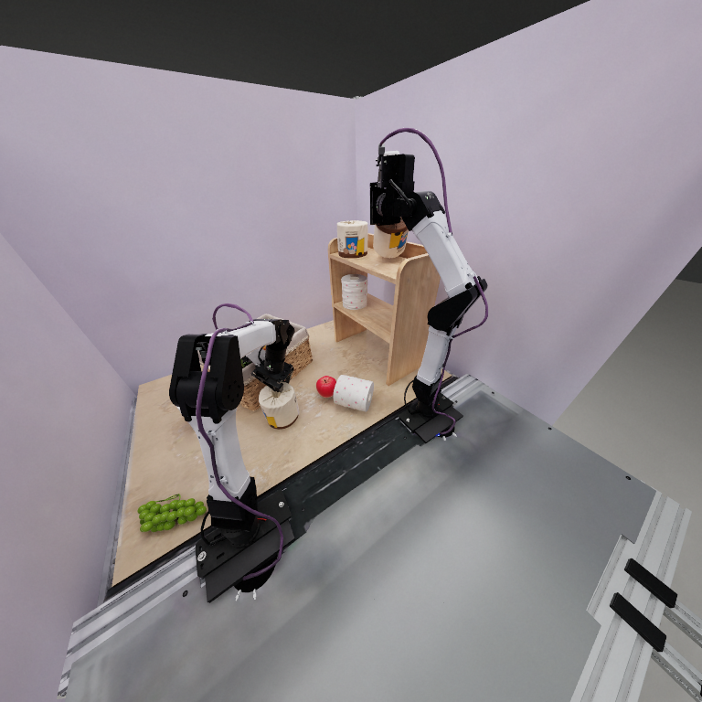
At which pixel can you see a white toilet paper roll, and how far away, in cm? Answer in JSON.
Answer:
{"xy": [356, 389], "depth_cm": 76.9}

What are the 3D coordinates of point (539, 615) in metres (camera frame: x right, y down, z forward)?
(0.354, 0.496, 0.428)

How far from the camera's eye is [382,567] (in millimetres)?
486

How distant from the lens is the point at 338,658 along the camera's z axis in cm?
39.5

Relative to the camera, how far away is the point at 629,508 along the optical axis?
55.9 centimetres

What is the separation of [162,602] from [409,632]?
1.580 feet

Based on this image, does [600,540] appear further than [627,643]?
Yes

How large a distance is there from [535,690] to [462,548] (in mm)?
182

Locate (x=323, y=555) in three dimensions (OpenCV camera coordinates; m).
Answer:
(-0.062, 0.451, 0.504)

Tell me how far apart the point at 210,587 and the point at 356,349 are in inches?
34.29

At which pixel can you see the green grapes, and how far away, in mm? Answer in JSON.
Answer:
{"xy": [151, 521], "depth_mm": 538}

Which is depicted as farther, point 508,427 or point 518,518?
point 508,427

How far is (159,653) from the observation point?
404mm

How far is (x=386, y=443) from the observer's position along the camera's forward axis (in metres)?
0.714

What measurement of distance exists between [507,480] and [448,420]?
21.3cm

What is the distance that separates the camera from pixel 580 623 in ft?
1.374

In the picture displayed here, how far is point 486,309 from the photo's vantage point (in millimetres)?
502

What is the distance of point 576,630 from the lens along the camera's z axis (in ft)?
1.355

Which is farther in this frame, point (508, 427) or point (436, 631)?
point (508, 427)
